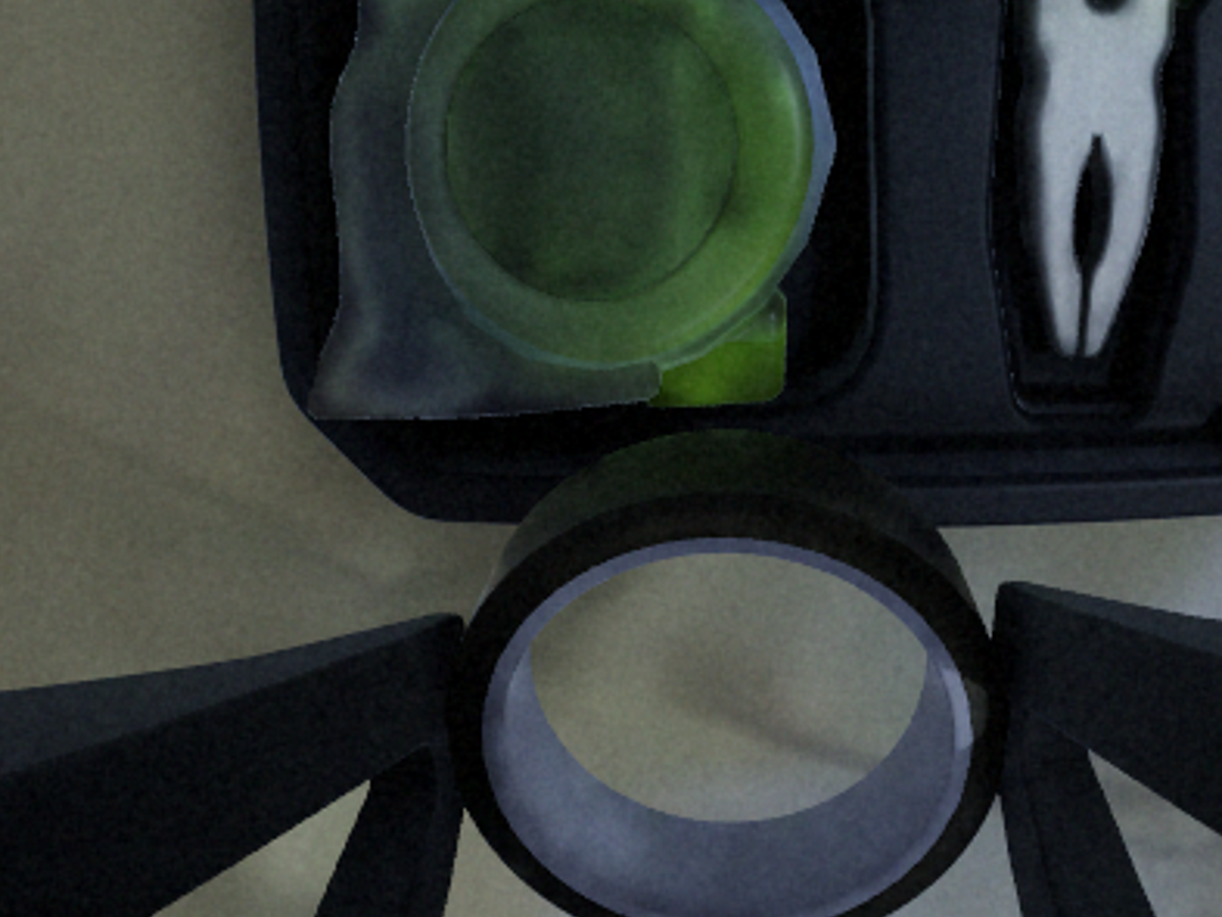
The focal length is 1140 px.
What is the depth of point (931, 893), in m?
0.201
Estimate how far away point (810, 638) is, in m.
0.186
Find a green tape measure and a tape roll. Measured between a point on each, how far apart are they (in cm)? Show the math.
Green tape measure: at (601, 197), depth ≈ 13.4 cm
Tape roll: at (884, 850), depth ≈ 10.1 cm
Difference in the image plane ≈ 7.3 cm
Depth difference = 13.4 - 10.1 = 3.3 cm
Straight-line distance = √(difference in the image plane² + depth difference²) = √(7.3² + 3.3²) = 8.0 cm
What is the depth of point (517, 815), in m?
0.096
